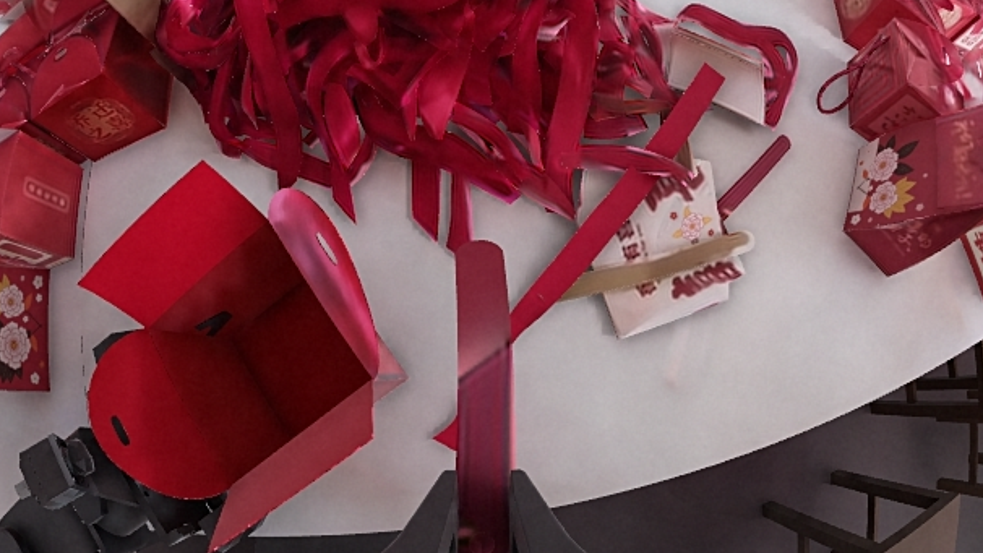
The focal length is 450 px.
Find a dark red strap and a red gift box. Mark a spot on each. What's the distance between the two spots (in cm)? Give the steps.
Dark red strap: pixel (484, 287), depth ≈ 13.3 cm
Red gift box: pixel (240, 401), depth ≈ 24.0 cm
Offset across the image ≈ 15.9 cm
Depth offset = 24.0 - 13.3 = 10.7 cm
Distance = sqrt(offset across the image^2 + depth offset^2) = sqrt(15.9^2 + 10.7^2) = 19.2 cm
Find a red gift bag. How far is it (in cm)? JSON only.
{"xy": [891, 211], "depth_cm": 24.0}
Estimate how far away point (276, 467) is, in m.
0.16
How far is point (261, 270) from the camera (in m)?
0.23
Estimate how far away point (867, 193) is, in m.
0.27
